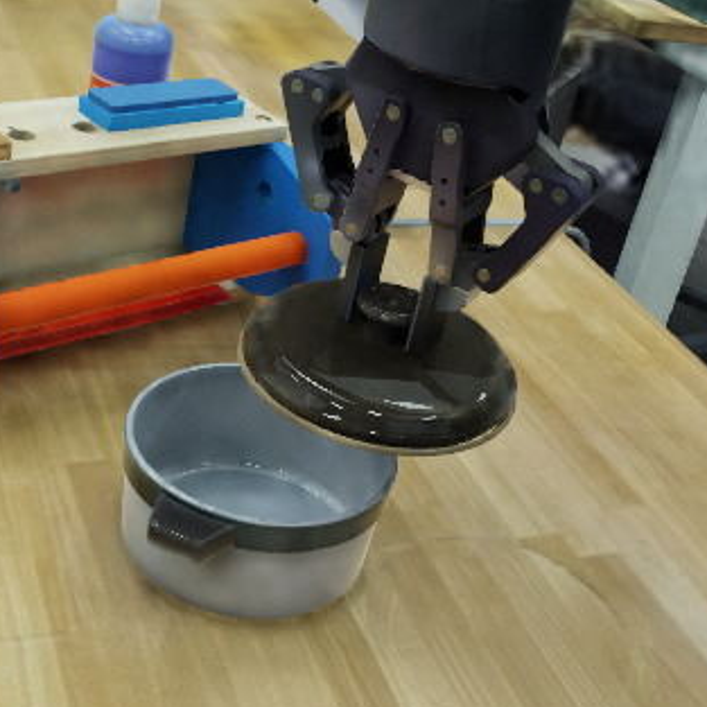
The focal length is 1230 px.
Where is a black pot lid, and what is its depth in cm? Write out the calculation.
Pixel: (400, 416)
Edge pixels: (241, 332), (516, 401)
Apparent span = √((516 − 241)² + (401 − 332)²) = 284 px
Actual span ≈ 12.1 cm
Distance = focal length × actual span ÷ apparent span = 1230 × 12.1 ÷ 284 = 52.4 cm
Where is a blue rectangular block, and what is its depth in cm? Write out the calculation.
Pixel: (147, 114)
Edge pixels: (81, 112), (236, 95)
Apparent span = √((236 − 81)² + (112 − 95)²) = 156 px
Actual span ≈ 9.4 cm
Distance = focal length × actual span ÷ apparent span = 1230 × 9.4 ÷ 156 = 74.1 cm
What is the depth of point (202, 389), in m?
0.61
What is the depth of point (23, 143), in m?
0.64
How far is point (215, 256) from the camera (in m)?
0.69
